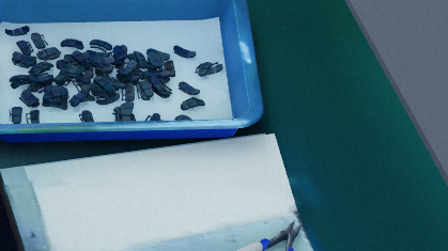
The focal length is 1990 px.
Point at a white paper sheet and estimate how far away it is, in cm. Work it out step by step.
Pixel: (201, 187)
Endpoints: (39, 215), (284, 165)
Apparent size = sqrt((284 - 39)^2 + (215 - 165)^2) = 250 px
Physical size ≈ 28.5 cm
Distance from the camera = focal length * physical size / apparent size = 1990 * 28.5 / 250 = 226.9 cm
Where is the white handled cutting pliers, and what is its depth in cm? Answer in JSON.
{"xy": [256, 248], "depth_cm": 212.5}
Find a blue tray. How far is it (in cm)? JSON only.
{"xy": [234, 18], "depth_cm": 237.6}
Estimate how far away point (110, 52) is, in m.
2.353
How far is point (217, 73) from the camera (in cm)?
234.8
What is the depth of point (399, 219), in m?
2.187
